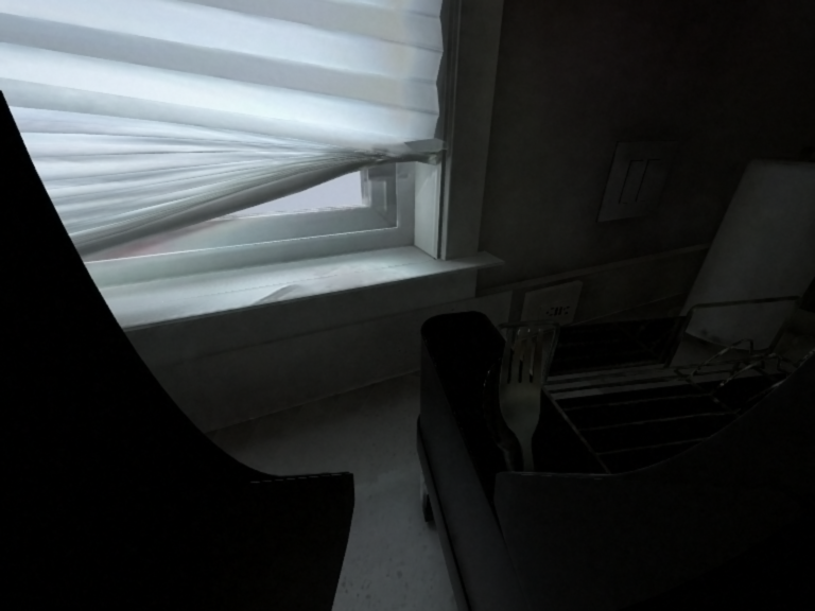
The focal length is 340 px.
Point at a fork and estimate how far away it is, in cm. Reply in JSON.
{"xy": [524, 409], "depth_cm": 19.7}
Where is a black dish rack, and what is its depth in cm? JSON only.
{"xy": [707, 411], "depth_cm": 38.7}
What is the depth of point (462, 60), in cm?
35.8
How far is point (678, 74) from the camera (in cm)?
51.8
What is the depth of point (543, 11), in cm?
39.1
